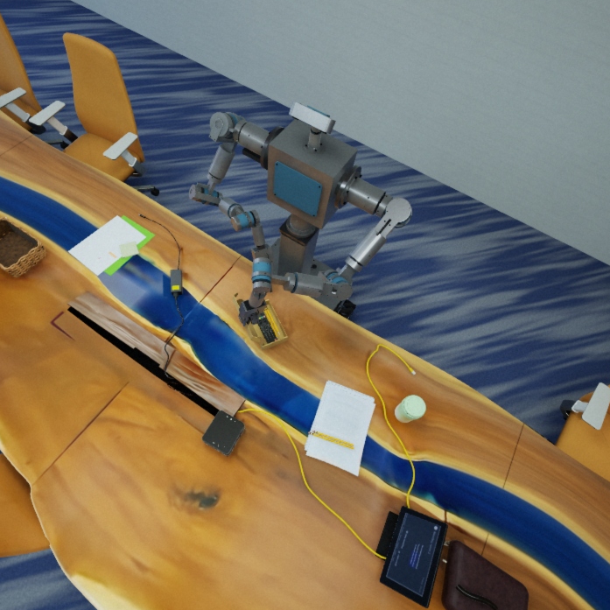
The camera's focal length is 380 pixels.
depth of the white paper sheet at 92,253
[m] Reply in plain English.
=> The camera sees the white paper sheet at 92,253 at a depth of 1.81m.
The woven basket at 14,240 is how far from the camera? [m] Reply in plain English.
=> The photo places the woven basket at 14,240 at a depth of 1.80m.
How far off is the woven basket at 14,240 from the brown wooden panel at 103,312? [m] Reply in plain English.
=> The Euclidean distance from the brown wooden panel at 103,312 to the woven basket at 14,240 measures 0.62m.
I want the one farther from the camera, the black square box at 220,438 or the brown wooden panel at 103,312. Reply in plain English.
=> Out of the black square box at 220,438 and the brown wooden panel at 103,312, the one further from the camera is the brown wooden panel.
Depth-wise, the brown cardboard box at 255,335 or the black tablet at 420,554: which comes first? Reply in plain English.
=> Of the brown cardboard box at 255,335 and the black tablet at 420,554, the one in front from the camera's view is the black tablet.
Which is the closer of the two, pixel 414,233 or pixel 368,380? Reply in plain English.
=> Pixel 414,233 and pixel 368,380 differ in depth, and the closer of them is pixel 368,380.
